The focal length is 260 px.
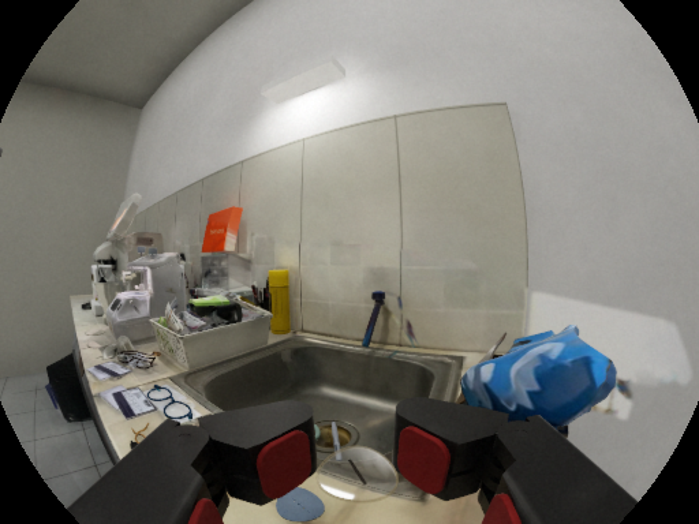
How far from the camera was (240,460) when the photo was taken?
3.01 inches

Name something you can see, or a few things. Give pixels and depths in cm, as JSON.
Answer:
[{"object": "clear lens", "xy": [339, 468], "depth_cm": 10.7}, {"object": "white basket", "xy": [243, 335], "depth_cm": 55.3}]

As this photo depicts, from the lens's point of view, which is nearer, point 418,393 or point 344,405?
point 418,393

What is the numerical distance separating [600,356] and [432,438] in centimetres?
15.2

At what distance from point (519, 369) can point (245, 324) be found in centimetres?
55.0

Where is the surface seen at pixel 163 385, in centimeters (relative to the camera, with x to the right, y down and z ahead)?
(-32.6, 21.6, 33.4)

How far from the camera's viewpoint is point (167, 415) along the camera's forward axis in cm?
25.0

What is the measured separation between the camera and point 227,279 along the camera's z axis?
776 mm

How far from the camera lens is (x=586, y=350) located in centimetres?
13.0

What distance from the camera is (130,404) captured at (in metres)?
0.25

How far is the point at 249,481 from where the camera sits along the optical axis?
76 millimetres

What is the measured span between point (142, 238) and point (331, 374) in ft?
2.58

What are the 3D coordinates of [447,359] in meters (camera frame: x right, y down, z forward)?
(0.213, 0.213, 0.512)

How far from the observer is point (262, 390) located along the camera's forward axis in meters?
0.53

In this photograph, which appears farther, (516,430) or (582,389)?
(582,389)

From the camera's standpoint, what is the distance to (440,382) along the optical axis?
1.343 feet

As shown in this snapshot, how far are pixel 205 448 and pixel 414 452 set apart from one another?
89 mm

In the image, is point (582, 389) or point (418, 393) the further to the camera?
point (418, 393)
